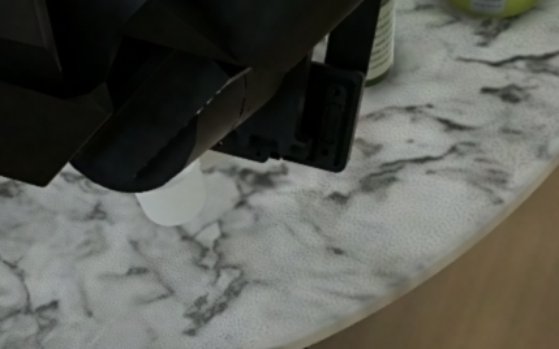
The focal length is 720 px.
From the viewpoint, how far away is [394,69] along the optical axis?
536mm

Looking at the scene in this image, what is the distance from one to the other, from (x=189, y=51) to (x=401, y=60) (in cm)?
35.4

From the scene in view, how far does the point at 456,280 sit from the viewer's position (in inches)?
48.64

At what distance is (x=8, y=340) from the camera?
0.450m

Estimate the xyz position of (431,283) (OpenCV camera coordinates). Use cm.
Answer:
(25.9, 18.5, 123.7)

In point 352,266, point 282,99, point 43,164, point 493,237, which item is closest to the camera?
point 43,164

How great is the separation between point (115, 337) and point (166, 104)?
260mm

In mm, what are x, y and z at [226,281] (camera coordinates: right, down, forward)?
(-34, 68, 456)

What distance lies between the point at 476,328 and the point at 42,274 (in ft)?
2.881

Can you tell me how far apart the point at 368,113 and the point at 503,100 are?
0.094 m

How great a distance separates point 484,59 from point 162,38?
0.378 metres

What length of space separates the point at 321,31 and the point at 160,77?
0.166 feet

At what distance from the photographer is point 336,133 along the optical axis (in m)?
0.343

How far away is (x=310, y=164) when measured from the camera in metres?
0.353

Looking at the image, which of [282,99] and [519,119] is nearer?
[282,99]

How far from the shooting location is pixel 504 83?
1.698 ft

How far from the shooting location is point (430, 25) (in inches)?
21.86

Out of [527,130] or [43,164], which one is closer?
[43,164]

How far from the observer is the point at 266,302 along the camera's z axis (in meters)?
0.446

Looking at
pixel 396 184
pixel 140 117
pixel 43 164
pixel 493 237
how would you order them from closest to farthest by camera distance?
pixel 43 164 → pixel 140 117 → pixel 396 184 → pixel 493 237

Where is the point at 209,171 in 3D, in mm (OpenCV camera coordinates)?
(-49, -2, 504)

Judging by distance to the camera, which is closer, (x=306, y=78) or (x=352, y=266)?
(x=306, y=78)

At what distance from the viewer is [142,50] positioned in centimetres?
21.9
